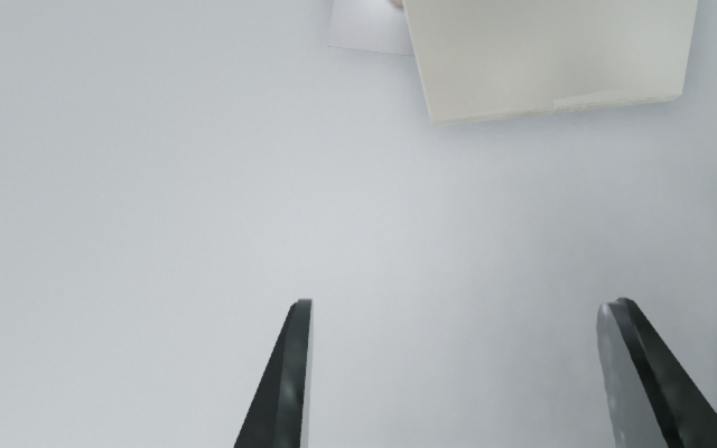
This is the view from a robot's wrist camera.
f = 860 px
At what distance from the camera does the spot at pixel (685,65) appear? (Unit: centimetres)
about 20.2 cm

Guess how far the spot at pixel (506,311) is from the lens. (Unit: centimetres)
about 21.0 cm

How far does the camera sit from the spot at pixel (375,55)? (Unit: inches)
about 8.6 in

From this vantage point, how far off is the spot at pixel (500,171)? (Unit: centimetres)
about 21.4 cm

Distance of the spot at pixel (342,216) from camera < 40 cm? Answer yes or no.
yes

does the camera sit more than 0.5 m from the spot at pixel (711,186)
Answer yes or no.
no

